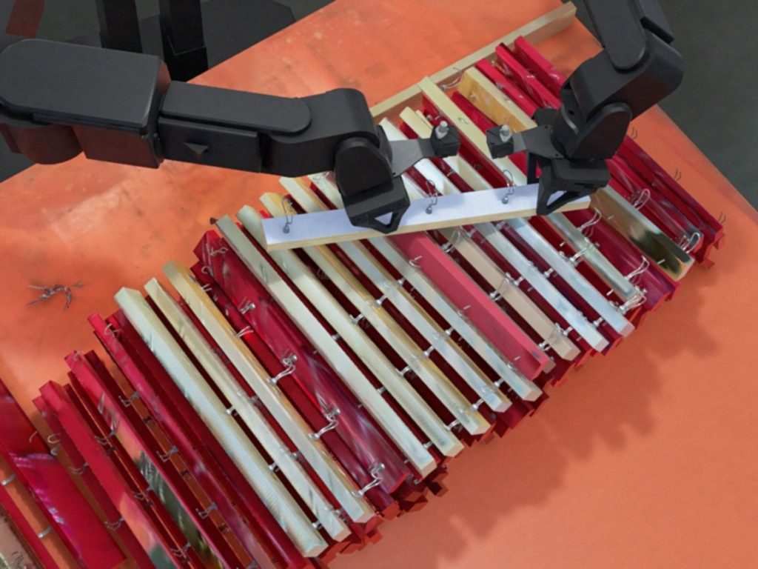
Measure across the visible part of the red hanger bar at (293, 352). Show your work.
Physical size ≈ 36.6 cm
Endpoints: (200, 239), (400, 484)
Apparent size = √((400 − 200)² + (484 − 239)²) = 316 px
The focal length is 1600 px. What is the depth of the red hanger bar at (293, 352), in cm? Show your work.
Depth = focal length × physical size ÷ apparent size = 1600 × 36.6 ÷ 316 = 185.3 cm
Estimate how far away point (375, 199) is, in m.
1.675
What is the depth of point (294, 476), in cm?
174.8
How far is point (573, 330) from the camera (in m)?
1.843
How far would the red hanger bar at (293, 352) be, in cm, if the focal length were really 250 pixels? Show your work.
Depth = focal length × physical size ÷ apparent size = 250 × 36.6 ÷ 316 = 29.0 cm
